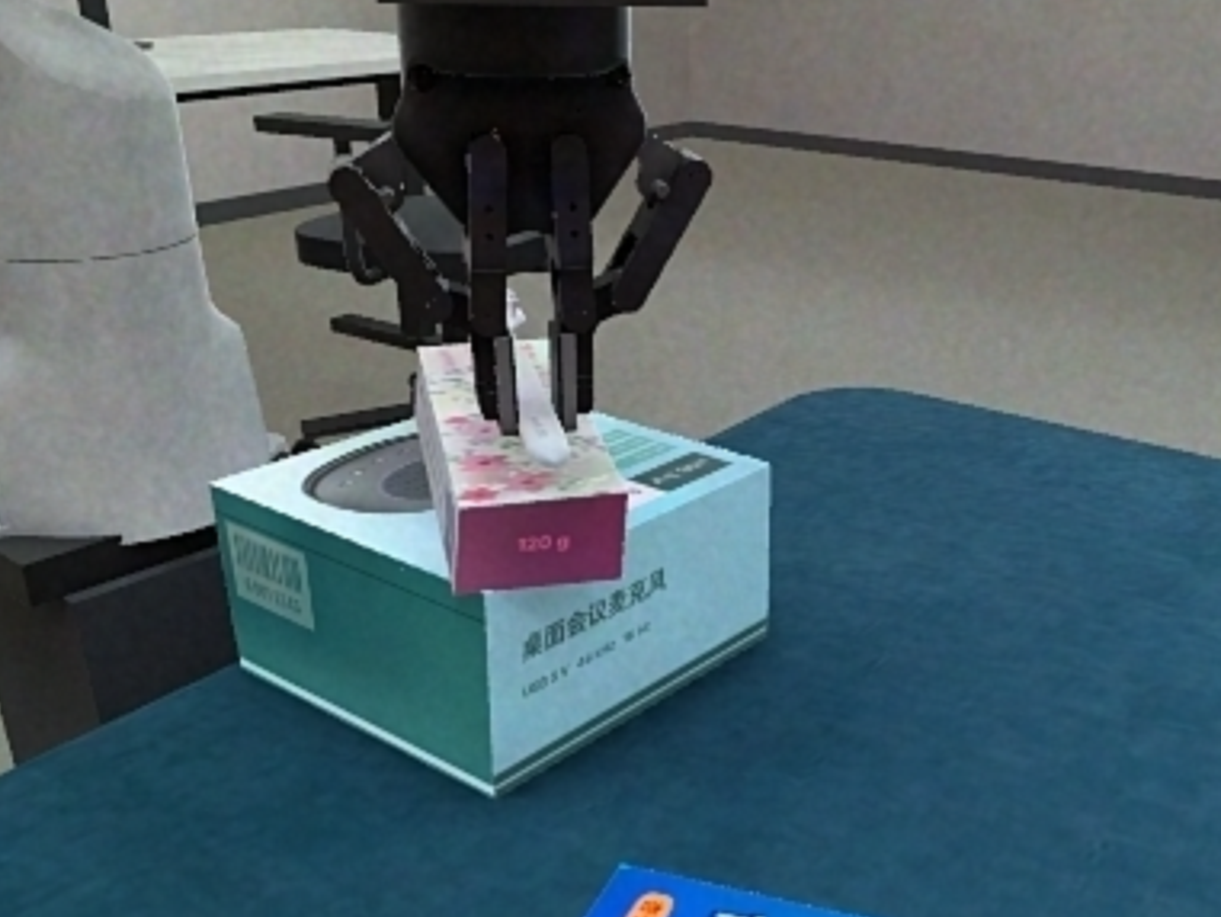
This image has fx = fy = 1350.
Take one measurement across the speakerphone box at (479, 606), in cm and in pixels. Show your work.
Actual size ~ 23.4 cm
Edges: (231, 615), (768, 596)
Apparent size = sqrt((768 - 231)**2 + (615 - 596)**2) = 537 px
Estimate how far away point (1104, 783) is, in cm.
53.6
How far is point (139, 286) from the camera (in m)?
0.66
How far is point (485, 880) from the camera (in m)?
0.47
